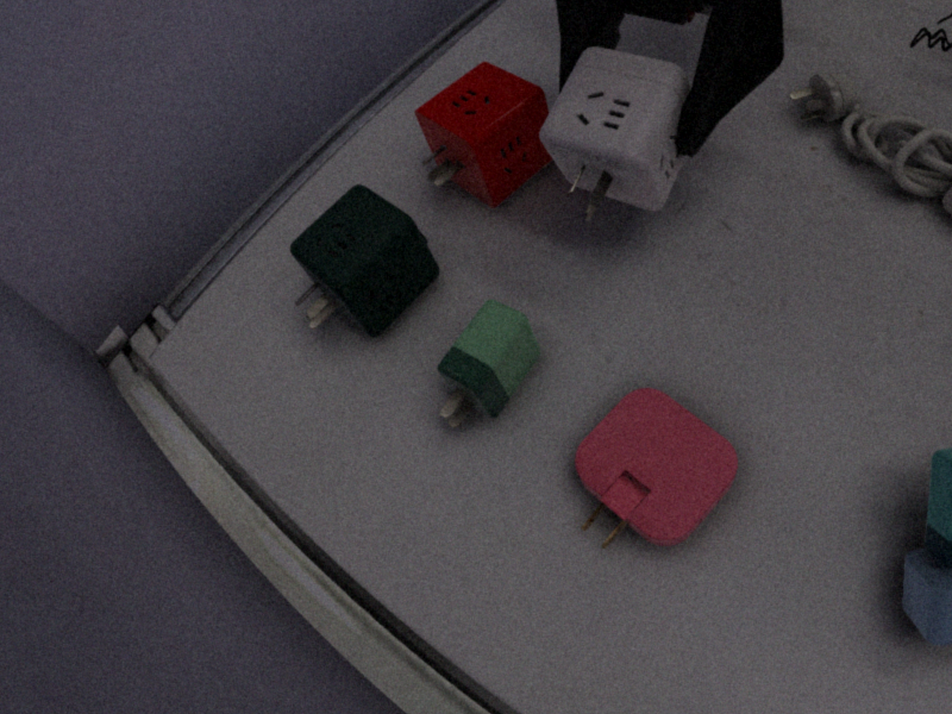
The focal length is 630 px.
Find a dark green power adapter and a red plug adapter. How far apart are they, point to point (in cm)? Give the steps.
Dark green power adapter: at (389, 258), depth ≈ 32.8 cm
Red plug adapter: at (463, 120), depth ≈ 35.8 cm
Offset across the image ≈ 9.0 cm
Depth offset = 35.8 − 32.8 = 3.0 cm
Straight-line distance = √(offset across the image² + depth offset²) = √(9.0² + 3.0²) = 9.5 cm
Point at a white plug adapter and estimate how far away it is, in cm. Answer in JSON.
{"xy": [594, 133], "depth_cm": 27.9}
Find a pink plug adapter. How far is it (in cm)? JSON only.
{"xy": [672, 499], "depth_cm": 26.3}
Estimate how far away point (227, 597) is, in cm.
23.3
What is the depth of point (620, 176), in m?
0.291
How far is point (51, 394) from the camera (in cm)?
25.9
